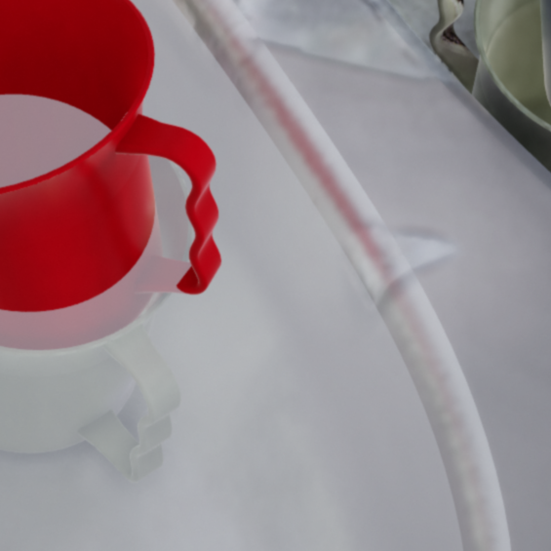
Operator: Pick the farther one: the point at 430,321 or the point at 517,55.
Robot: the point at 517,55
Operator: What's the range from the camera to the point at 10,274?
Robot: approx. 0.594 metres
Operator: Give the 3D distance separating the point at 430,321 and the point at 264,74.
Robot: approx. 0.091 metres
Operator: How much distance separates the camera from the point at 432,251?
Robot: approx. 0.616 metres
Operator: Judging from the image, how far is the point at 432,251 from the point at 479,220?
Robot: approx. 0.017 metres
